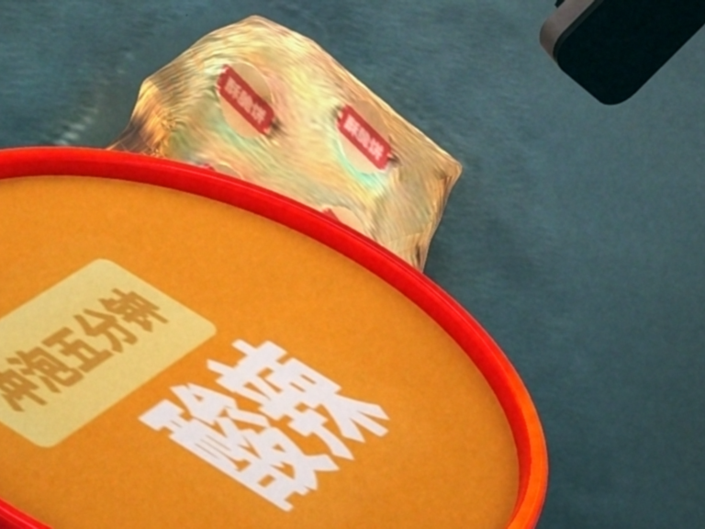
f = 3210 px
Query: how far away is the spot at (567, 114) from the camera in this shot
Roughly is fine.
Result: 87 cm.
Query: how far away is the spot at (352, 336) from the camera in this shot
Roughly is fine.
Result: 53 cm.
Query: how far away is the spot at (676, 187) from the camera in this shot
Roughly is fine.
Result: 86 cm.
Query: how far away is the spot at (349, 185) from the camera in this shot
Roughly is fine.
Result: 72 cm.
Query: how far away is the spot at (59, 208) from the camera in this shot
Roughly is fine.
Result: 54 cm.
Query: how far away is the spot at (38, 420) from the camera in this shot
Roughly is fine.
Result: 49 cm.
